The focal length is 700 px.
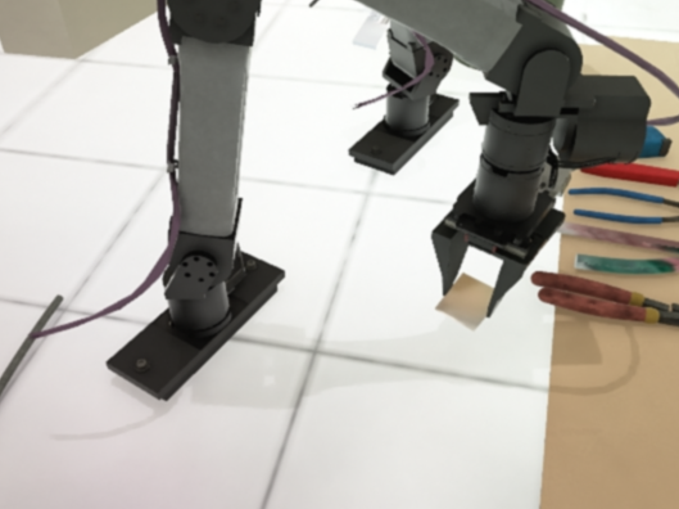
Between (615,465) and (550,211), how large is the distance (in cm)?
24.3

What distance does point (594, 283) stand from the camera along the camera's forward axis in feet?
2.573

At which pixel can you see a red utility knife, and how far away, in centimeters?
(641, 175), 94.6 centimeters

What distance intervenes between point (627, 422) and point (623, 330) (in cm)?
12.0

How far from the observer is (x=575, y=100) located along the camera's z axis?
55.8cm

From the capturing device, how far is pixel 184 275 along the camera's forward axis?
2.184 ft

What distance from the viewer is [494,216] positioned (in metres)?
0.637

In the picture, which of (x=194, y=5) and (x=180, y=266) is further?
(x=180, y=266)

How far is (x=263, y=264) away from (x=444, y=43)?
1.240 feet

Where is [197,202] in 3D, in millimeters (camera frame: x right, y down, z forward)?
(-129, -47, 626)

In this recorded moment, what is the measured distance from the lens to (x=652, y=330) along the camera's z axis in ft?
2.481

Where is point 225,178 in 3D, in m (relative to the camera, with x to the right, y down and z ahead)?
(-0.101, -0.067, 0.613)

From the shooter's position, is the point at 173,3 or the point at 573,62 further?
the point at 573,62

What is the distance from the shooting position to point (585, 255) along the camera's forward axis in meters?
0.823

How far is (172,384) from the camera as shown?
0.697m

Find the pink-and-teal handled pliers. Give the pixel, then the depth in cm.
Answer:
[673,246], 83.7 cm

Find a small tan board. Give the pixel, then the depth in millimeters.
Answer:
(471, 294), 706 millimeters

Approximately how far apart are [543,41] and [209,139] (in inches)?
10.89

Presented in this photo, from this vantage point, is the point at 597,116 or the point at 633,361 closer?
the point at 597,116

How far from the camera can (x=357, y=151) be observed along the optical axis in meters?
0.990
